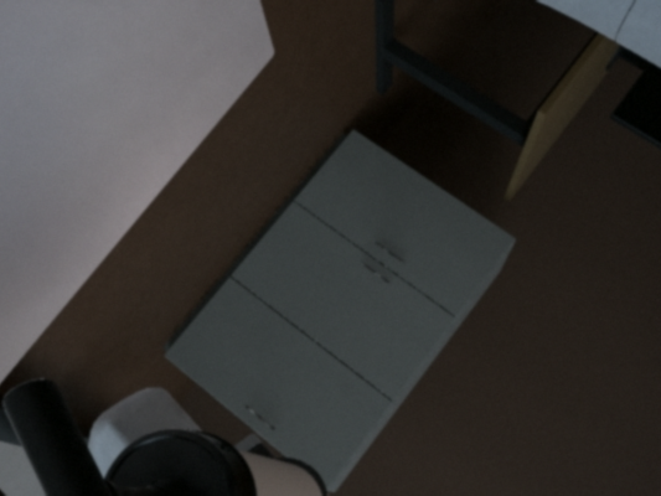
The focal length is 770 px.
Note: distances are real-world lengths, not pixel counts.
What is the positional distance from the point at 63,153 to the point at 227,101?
163 millimetres

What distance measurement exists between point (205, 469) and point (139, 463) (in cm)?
1.8

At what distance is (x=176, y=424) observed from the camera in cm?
36.7

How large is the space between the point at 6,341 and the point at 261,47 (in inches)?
11.09

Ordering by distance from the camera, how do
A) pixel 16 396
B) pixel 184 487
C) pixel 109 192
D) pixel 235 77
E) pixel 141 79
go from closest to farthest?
pixel 16 396 → pixel 184 487 → pixel 141 79 → pixel 109 192 → pixel 235 77

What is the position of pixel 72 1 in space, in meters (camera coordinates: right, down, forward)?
(-0.131, -0.125, 0.392)

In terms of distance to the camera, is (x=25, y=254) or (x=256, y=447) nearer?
(x=256, y=447)

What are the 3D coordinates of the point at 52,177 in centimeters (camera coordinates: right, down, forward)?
(-16.8, -4.2, 46.7)

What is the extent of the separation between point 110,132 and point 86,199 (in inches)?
2.05

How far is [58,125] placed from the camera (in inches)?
17.43

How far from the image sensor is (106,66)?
17.54 inches

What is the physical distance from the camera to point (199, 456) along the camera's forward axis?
196 mm

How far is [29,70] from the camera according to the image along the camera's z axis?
0.396 metres

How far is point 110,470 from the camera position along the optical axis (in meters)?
0.198

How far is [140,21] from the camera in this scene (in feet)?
1.468

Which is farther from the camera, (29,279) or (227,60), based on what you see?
(227,60)

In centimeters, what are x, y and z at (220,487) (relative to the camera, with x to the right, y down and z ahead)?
(-2.7, 6.0, 19.2)

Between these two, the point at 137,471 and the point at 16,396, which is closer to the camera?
the point at 16,396

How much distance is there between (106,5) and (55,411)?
31.0cm

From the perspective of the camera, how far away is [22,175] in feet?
1.452

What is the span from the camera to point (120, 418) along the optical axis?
0.360 metres

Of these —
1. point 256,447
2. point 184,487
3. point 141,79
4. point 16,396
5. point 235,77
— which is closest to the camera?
point 16,396

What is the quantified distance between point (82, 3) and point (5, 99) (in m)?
0.064
